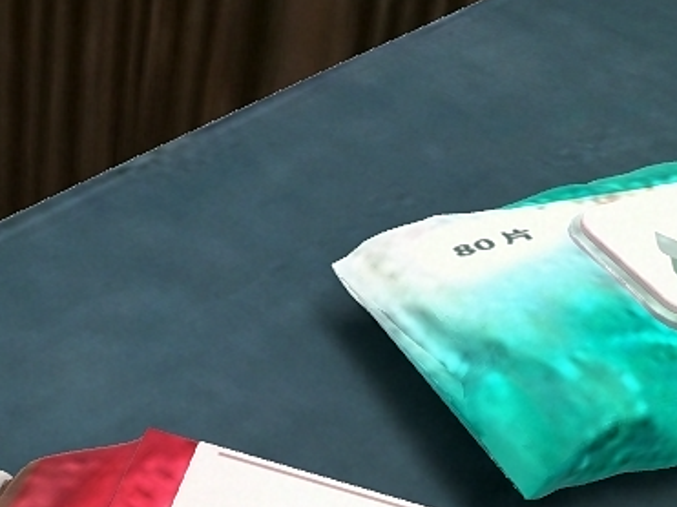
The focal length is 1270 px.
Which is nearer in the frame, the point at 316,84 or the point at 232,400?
the point at 232,400

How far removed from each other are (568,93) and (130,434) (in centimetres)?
25.8

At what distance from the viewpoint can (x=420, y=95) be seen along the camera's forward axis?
19.46 inches

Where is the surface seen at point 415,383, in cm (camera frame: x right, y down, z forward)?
(2.2, 3.7, 36.6)

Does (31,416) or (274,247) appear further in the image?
(274,247)

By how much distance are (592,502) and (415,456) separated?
0.05 meters

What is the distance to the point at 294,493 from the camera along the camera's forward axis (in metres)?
0.25

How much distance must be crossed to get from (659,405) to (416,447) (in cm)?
6.5

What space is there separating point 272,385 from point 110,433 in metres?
0.05

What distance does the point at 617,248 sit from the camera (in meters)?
0.35

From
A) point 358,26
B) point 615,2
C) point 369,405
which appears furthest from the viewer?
point 358,26

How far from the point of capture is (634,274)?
346 mm

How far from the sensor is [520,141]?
480 millimetres

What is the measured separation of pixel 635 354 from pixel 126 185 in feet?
0.58

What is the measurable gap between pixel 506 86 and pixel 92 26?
409mm

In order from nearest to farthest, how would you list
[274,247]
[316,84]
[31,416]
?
[31,416] → [274,247] → [316,84]

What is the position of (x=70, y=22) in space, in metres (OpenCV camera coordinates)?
(-0.176, -0.151, 0.829)

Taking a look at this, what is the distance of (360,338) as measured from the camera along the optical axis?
0.38 m

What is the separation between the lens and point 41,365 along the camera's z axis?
1.135ft

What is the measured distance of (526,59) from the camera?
20.91 inches

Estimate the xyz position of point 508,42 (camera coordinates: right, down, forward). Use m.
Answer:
(0.071, -0.088, 0.540)

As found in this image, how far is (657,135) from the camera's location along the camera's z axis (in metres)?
0.50

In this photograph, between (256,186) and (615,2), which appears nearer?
(256,186)
